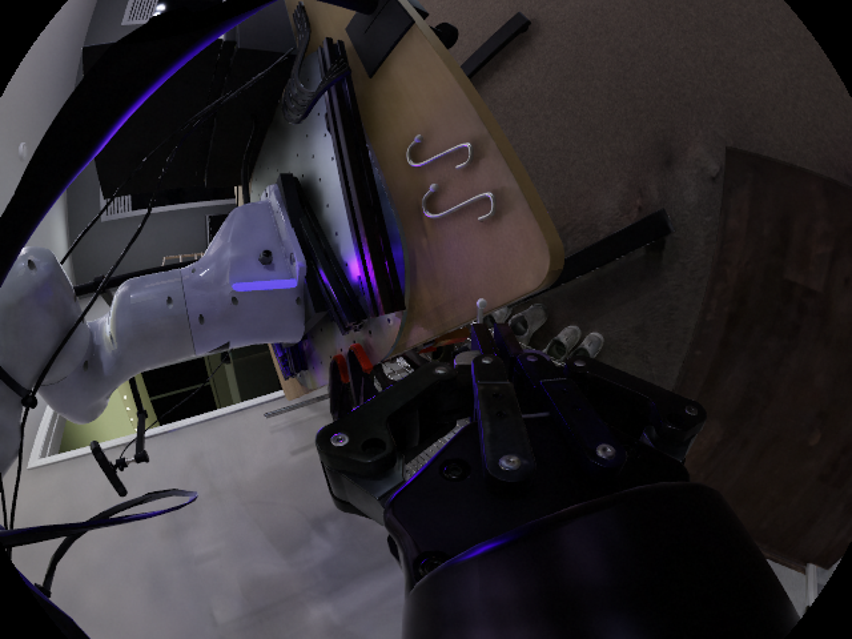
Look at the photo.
The axial distance from the jaws to the steel hook at (x=465, y=164) is 8.9 cm.
To point right at the steel hook at (x=465, y=164), I need to shift 0.4 cm left and 9.7 cm up.
